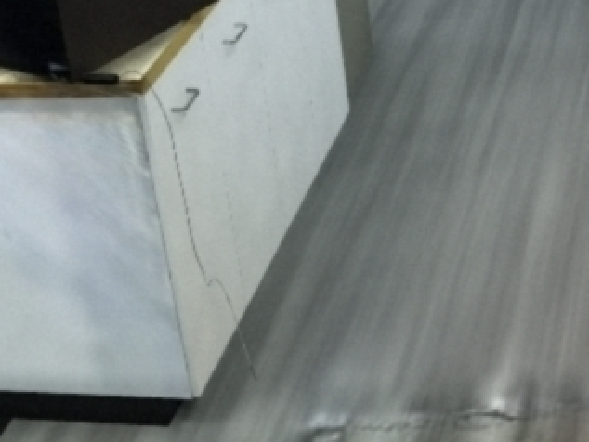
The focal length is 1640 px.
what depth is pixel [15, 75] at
11.0 feet.
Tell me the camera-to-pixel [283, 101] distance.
13.8 feet.
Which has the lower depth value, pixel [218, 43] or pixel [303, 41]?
Pixel [218, 43].
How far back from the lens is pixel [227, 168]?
12.4 feet.
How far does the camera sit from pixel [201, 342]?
11.9 feet.
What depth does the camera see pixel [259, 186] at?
13.2 feet.
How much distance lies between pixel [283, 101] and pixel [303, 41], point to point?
0.8 feet.
